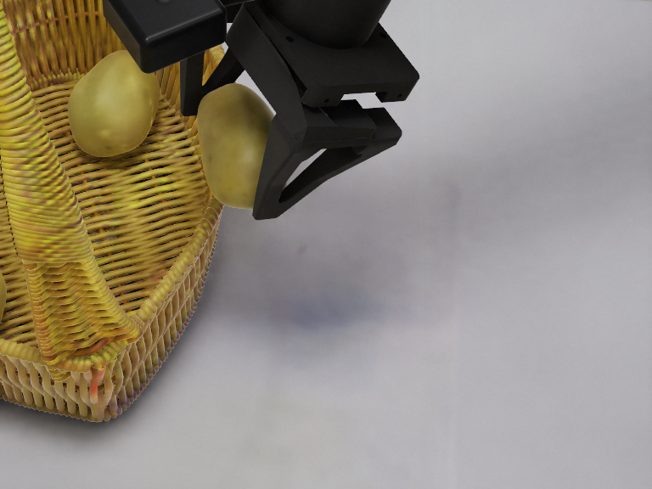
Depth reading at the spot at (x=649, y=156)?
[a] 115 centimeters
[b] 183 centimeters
[a]
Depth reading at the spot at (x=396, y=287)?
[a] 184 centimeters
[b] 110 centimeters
[b]
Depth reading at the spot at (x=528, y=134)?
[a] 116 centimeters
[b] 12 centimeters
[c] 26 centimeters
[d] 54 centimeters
[a]
